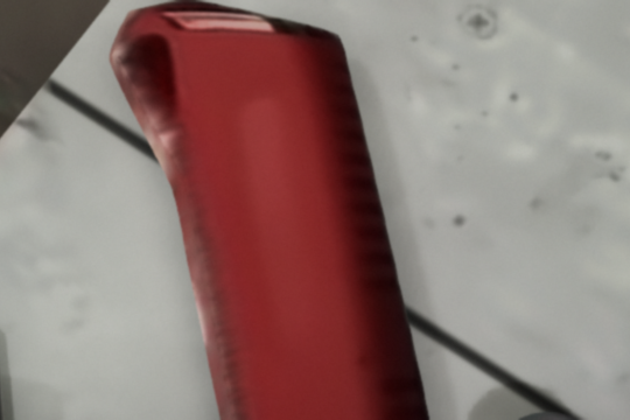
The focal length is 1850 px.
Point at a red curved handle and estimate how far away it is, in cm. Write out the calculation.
Position in the image: (312, 201)
Edge pixels: (183, 238), (377, 190)
Span in pixels = sqrt((377 - 183)^2 + (238 - 190)^2) = 200 px
Actual span ≈ 4.1 cm
Distance from the camera = focal length * actual span / span in pixels = 1850 * 4.1 / 200 = 37.9 cm
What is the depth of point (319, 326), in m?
0.369
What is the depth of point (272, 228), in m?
0.376
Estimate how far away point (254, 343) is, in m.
0.369
